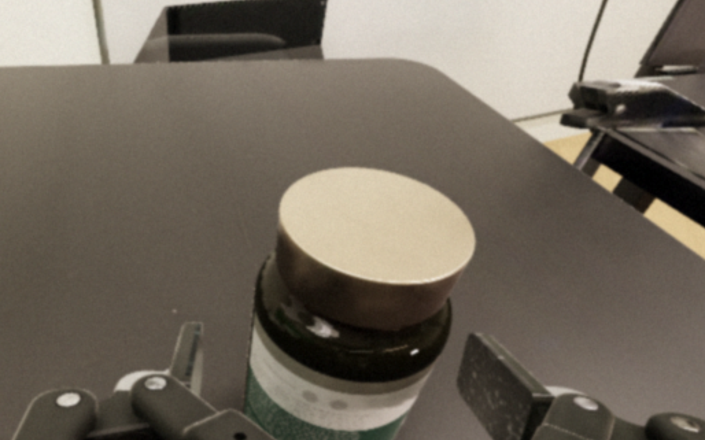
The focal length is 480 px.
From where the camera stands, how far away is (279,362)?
0.462ft

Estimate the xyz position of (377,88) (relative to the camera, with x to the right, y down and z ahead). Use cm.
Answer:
(1.5, -13.2, 55.0)

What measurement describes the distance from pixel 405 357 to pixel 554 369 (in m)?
0.165

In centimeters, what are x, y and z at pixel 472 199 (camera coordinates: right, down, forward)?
(8.1, -1.1, 39.7)

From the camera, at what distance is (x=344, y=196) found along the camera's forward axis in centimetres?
14.6

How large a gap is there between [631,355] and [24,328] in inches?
12.66

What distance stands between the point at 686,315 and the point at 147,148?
37.6cm

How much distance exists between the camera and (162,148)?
0.376 metres

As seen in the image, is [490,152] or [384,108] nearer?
[490,152]

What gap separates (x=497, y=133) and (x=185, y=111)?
0.286 m

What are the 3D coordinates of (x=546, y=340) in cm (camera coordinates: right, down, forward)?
(9.9, 6.9, 28.7)

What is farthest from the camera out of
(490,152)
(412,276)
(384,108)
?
(384,108)

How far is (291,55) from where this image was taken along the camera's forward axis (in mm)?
1249

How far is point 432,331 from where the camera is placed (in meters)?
0.144

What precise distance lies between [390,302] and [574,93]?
51.6cm

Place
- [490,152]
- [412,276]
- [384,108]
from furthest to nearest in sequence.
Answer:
[384,108]
[490,152]
[412,276]

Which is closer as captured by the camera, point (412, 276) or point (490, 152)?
point (412, 276)

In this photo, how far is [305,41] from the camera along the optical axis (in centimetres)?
130.6

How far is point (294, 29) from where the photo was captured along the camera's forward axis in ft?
4.158

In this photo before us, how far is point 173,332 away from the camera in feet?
0.756

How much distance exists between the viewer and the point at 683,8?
808 millimetres

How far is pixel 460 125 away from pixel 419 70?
0.137m
